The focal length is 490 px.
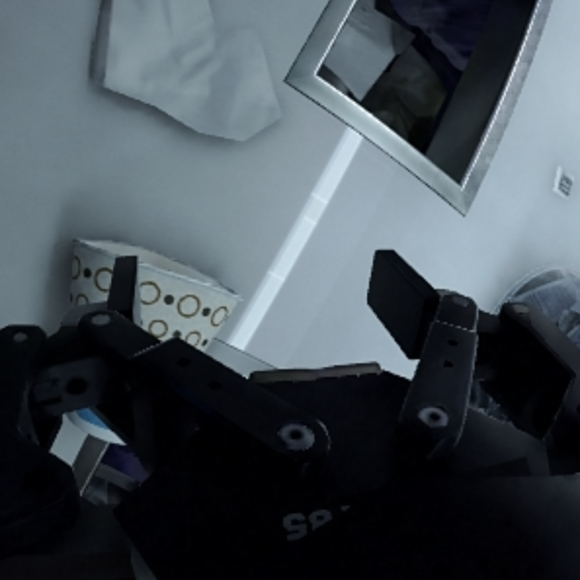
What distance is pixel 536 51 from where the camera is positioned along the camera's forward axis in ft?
1.265

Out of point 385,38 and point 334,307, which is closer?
point 334,307

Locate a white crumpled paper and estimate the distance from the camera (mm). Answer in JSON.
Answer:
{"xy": [141, 43], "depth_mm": 271}

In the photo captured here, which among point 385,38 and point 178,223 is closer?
point 178,223

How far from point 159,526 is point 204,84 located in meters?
0.284

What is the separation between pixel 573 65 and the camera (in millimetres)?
405

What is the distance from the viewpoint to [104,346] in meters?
0.099

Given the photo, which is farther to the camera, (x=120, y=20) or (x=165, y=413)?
(x=120, y=20)

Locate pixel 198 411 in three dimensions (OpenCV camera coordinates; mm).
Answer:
(-15, 21, 81)

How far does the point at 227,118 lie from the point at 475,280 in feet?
0.835

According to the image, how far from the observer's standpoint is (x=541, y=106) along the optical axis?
0.400 m

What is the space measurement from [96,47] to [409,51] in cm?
41.5

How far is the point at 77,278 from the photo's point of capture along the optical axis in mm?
268

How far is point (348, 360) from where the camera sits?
15.32 inches

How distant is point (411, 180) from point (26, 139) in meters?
0.280

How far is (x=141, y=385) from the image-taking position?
92 millimetres

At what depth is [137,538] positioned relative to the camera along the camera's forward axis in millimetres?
64

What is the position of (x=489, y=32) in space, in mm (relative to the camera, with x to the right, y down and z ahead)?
(217, -257, 431)
